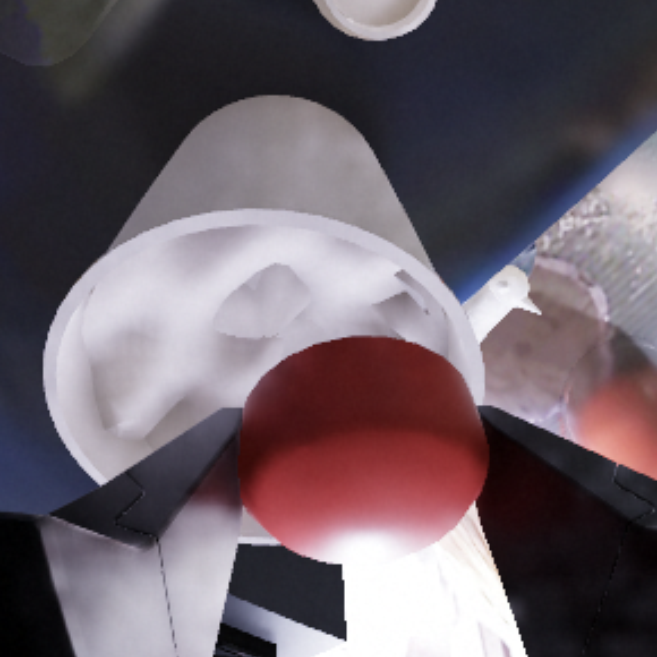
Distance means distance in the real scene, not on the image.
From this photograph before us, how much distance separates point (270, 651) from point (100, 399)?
0.374 m

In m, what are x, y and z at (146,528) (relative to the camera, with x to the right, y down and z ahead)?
(-0.018, 0.021, 0.060)

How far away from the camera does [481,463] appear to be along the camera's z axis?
95mm

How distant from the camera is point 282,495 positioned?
3.65 inches

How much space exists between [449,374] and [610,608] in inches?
1.75

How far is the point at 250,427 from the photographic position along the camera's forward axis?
0.312ft

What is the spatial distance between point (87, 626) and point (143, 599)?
0.042 ft

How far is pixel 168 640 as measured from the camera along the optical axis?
61mm

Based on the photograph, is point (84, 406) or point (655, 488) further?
point (84, 406)

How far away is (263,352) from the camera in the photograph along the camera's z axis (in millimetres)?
178

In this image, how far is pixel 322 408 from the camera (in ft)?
0.286

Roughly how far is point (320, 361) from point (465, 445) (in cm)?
2.5

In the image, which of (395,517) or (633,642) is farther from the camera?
(395,517)

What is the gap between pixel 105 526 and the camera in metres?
0.060

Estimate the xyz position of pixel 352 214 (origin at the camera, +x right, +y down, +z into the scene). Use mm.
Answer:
(5, -25, 138)

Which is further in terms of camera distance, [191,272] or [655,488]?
[191,272]

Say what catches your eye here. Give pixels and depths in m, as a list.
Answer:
- red-capped container (309, 472): 0.090 m

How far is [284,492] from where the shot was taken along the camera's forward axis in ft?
0.303
